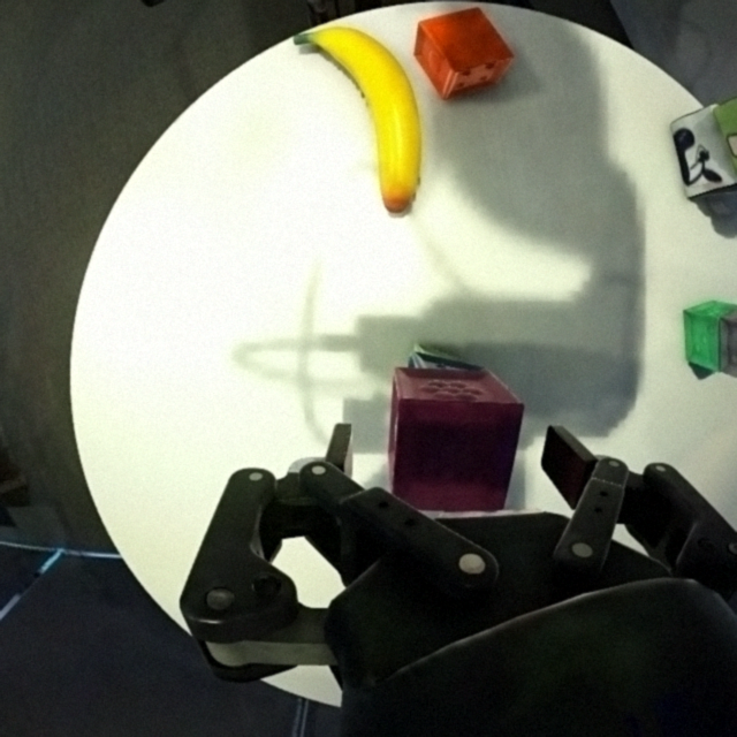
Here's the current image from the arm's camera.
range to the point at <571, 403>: 31.4 centimeters
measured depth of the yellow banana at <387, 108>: 22.6 centimeters
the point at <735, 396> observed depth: 30.6 centimeters
